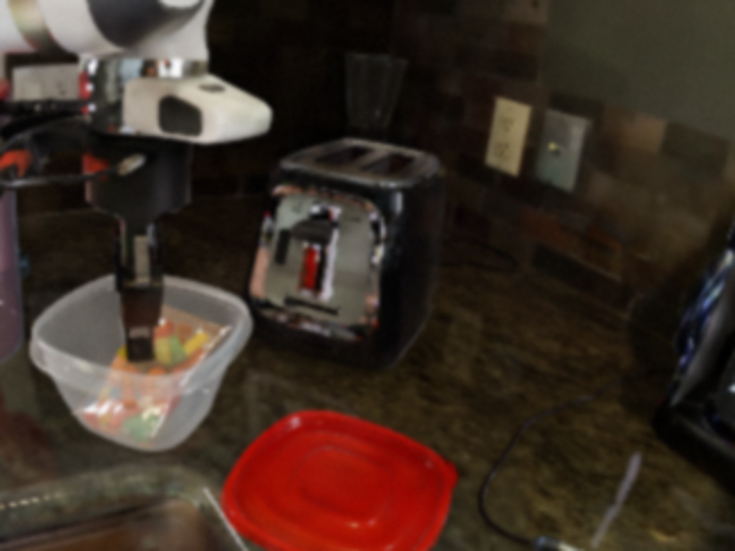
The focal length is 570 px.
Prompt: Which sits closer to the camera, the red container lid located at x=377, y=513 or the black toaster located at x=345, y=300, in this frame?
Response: When the red container lid located at x=377, y=513 and the black toaster located at x=345, y=300 are compared by distance to the camera, the closer is the red container lid.

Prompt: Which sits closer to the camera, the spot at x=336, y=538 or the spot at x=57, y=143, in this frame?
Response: When the spot at x=336, y=538 and the spot at x=57, y=143 are compared by distance to the camera, the closer is the spot at x=57, y=143.

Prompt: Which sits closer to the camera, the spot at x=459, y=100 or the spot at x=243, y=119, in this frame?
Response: When the spot at x=459, y=100 and the spot at x=243, y=119 are compared by distance to the camera, the closer is the spot at x=243, y=119.

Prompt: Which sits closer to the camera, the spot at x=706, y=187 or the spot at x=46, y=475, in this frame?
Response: When the spot at x=706, y=187 and the spot at x=46, y=475 are compared by distance to the camera, the closer is the spot at x=46, y=475.

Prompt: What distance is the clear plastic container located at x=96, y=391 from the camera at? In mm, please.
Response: The distance from the camera to the clear plastic container located at x=96, y=391 is 336 millimeters.

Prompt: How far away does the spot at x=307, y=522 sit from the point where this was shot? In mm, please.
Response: The z-distance from the camera to the spot at x=307, y=522 is 360 millimeters.

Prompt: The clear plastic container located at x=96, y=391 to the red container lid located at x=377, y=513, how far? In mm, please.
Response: As the crow flies, the clear plastic container located at x=96, y=391 to the red container lid located at x=377, y=513 is 210 millimeters.

